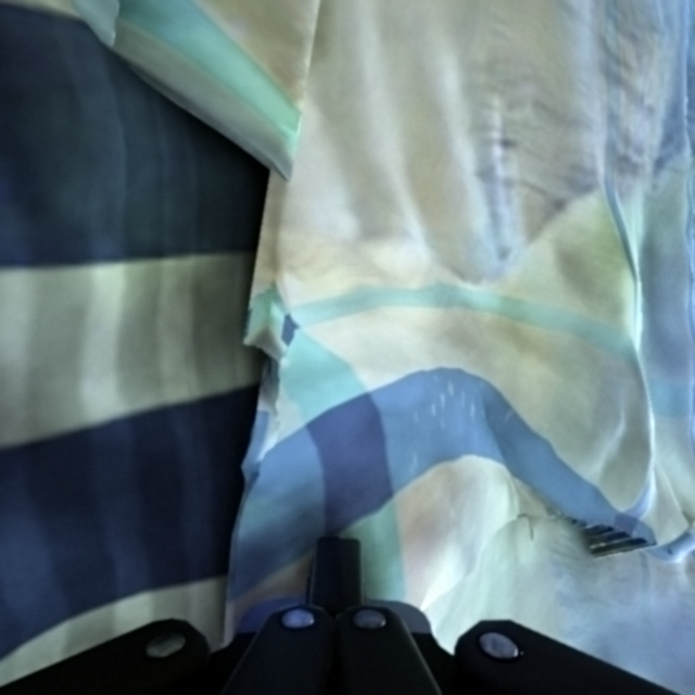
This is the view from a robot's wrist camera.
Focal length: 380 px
to get to pixel <571, 506>, which way does the gripper go and how far on each axis
Use cm. Tell me briefly. Estimate: 8.4 centimetres right, 0.7 centimetres up and 3.7 centimetres forward.
to get to pixel <662, 464>, which way does the gripper go and how far on each axis
Use cm. Tell me briefly. Estimate: 12.3 centimetres right, 2.1 centimetres up and 4.3 centimetres forward.
to get to pixel <476, 620>, which way does the gripper go and how far on each axis
Use cm. Tell me briefly. Estimate: 4.9 centimetres right, 3.4 centimetres down and 4.1 centimetres forward.
